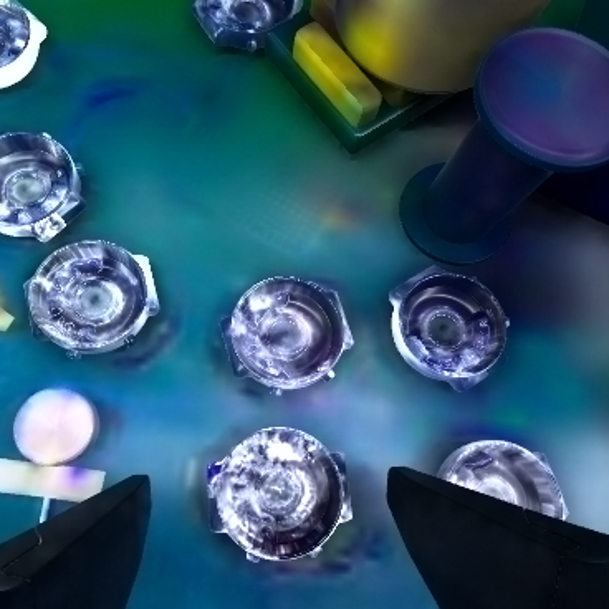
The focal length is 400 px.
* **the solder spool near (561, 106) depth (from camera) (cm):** 14.3
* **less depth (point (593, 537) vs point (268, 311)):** point (593, 537)
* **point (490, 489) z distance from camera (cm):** 15.2
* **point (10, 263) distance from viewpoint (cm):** 15.8
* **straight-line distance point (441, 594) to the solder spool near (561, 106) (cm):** 14.1
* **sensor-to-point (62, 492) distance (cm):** 12.5
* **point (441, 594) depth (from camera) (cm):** 7.7
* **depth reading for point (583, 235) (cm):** 20.9
